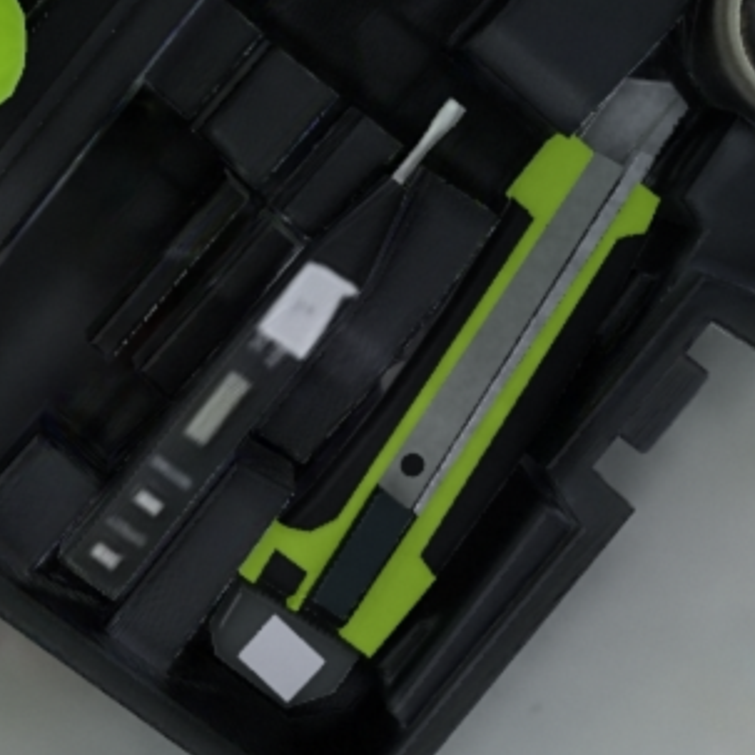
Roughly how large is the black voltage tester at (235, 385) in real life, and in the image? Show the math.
Actual span: about 13.0 cm
Endpoints: (81, 577), (460, 105)
Span in the image = sqrt((460 - 81)^2 + (577 - 105)^2) = 605 px
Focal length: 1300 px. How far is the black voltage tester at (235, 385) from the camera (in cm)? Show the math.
Distance from the camera = focal length * actual span / span in the image = 1300 * 13.0 / 605 = 27.9 cm
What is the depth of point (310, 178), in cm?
28.0
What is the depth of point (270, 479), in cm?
28.4
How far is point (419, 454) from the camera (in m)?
0.289
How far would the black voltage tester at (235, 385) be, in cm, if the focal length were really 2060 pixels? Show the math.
Distance from the camera = focal length * actual span / span in the image = 2060 * 13.0 / 605 = 44.3 cm
